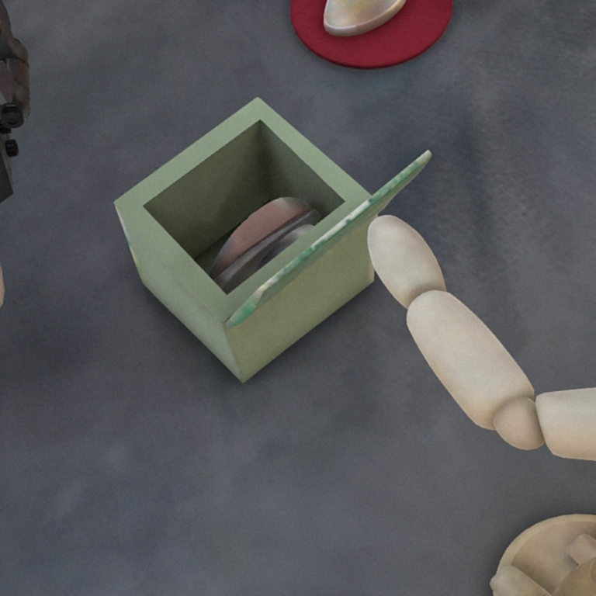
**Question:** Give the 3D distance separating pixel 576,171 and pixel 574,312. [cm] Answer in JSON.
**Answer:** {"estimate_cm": 8}

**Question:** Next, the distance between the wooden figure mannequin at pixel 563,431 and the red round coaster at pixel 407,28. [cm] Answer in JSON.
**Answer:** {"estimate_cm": 41}

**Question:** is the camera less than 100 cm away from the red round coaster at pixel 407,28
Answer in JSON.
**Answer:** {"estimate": true}

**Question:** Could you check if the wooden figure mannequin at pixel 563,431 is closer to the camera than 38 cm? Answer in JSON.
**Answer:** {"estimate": true}

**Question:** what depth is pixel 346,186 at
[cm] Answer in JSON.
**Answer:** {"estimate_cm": 46}

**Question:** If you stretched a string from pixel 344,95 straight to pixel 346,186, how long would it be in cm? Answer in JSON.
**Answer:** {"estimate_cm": 12}

